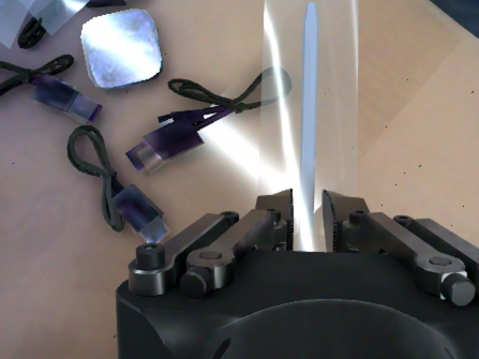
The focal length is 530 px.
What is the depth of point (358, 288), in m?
0.12
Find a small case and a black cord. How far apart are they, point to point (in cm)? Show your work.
Small case: at (117, 62), depth: about 28.5 cm
Black cord: at (152, 224), depth: about 27.7 cm
Offset in the image plane: about 8.8 cm
Depth offset = 28.5 - 27.7 = 0.8 cm
Total distance = sqrt(offset in the image plane^2 + depth offset^2) = sqrt(8.8^2 + 0.8^2) = 8.8 cm
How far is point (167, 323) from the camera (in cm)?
10.7
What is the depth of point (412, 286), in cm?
12.3
